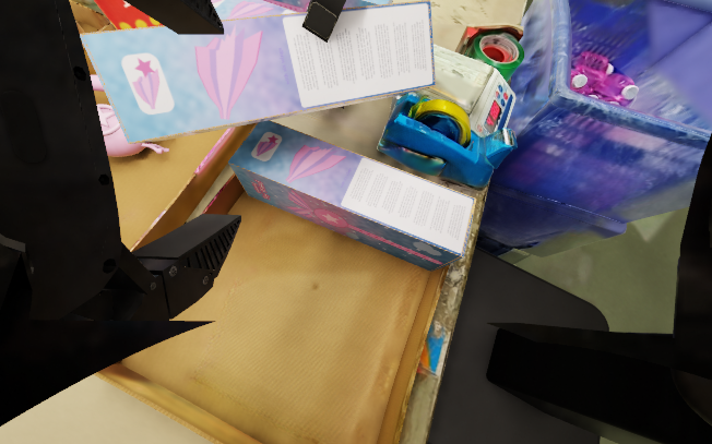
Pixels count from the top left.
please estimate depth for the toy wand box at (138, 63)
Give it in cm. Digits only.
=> 20
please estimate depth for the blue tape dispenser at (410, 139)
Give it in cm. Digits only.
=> 42
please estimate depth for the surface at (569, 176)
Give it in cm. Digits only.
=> 61
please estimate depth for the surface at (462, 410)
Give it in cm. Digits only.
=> 74
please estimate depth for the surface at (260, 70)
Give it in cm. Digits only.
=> 23
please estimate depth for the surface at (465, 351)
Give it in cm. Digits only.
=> 79
